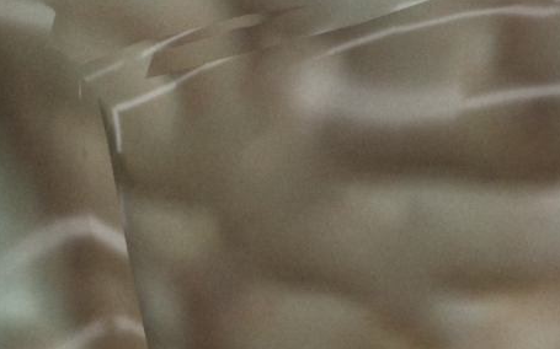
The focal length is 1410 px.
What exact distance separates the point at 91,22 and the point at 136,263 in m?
0.036

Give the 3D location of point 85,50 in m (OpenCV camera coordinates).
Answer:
(-0.028, -0.018, 0.208)

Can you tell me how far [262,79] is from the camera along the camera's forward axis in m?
0.204

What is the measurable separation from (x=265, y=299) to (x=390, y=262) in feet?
0.065

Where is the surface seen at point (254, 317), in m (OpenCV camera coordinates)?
(-0.004, 0.022, 0.217)

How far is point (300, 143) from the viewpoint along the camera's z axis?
0.687 ft

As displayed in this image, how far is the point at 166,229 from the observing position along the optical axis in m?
0.211

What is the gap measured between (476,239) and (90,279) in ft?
0.189

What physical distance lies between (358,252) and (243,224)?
0.059 feet

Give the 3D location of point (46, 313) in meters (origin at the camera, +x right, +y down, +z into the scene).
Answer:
(-0.034, 0.020, 0.211)

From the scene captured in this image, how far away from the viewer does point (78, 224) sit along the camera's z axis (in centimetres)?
20.7

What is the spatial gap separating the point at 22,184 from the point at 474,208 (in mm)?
67

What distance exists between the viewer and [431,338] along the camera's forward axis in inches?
8.60

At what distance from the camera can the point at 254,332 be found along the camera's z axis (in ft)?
0.713

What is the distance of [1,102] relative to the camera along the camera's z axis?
21.1 cm

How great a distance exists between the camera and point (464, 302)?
0.217 meters

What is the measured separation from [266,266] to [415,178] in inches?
1.02

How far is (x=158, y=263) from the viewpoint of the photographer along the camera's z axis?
0.696ft
